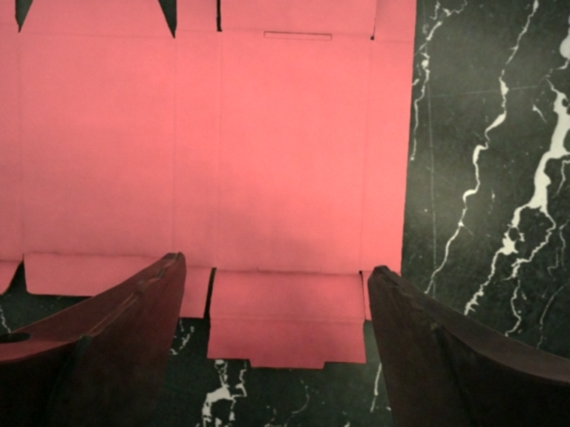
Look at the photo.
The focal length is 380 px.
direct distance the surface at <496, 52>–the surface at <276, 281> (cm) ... 16.8
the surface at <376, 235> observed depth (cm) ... 20.7
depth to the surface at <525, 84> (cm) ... 20.3
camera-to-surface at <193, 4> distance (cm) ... 19.6
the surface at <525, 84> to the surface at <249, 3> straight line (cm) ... 15.1
